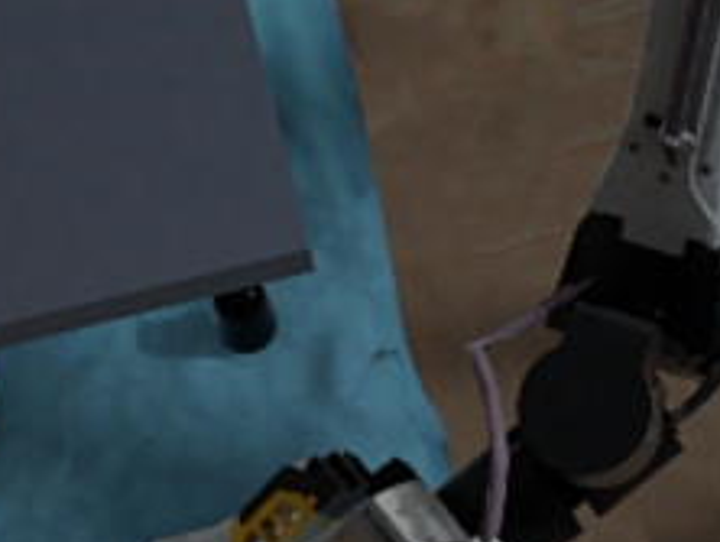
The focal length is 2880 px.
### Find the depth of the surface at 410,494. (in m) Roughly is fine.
approx. 1.2m

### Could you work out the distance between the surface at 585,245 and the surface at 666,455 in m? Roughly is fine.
approx. 0.1m

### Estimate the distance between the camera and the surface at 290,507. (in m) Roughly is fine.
approx. 1.3m

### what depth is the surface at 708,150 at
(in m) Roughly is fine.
approx. 1.2m

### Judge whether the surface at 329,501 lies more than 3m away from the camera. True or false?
false

